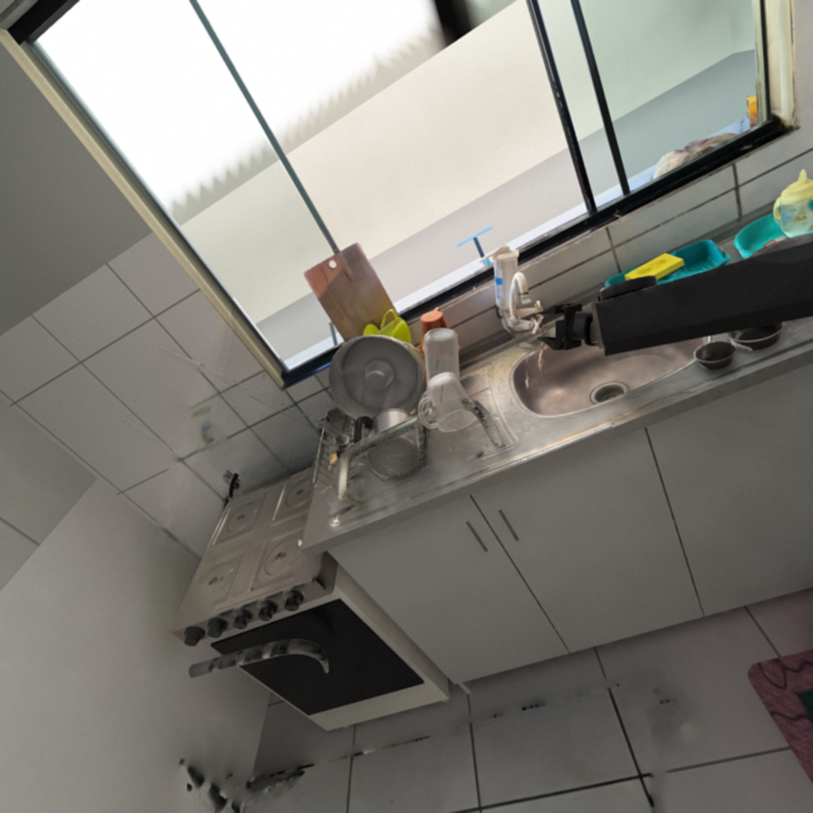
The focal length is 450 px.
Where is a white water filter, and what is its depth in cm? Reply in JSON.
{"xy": [502, 278], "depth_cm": 114.3}
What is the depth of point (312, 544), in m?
1.031
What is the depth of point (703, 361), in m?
0.840
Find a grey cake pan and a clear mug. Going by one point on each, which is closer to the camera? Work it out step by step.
Grey cake pan: pixel (382, 360), depth ~ 116.1 cm
Clear mug: pixel (457, 418), depth ~ 91.1 cm
Compare the depths: 91.1 < 116.1
Answer: clear mug
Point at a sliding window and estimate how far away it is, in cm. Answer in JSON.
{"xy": [166, 113], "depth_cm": 105.9}
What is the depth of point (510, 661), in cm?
136.2
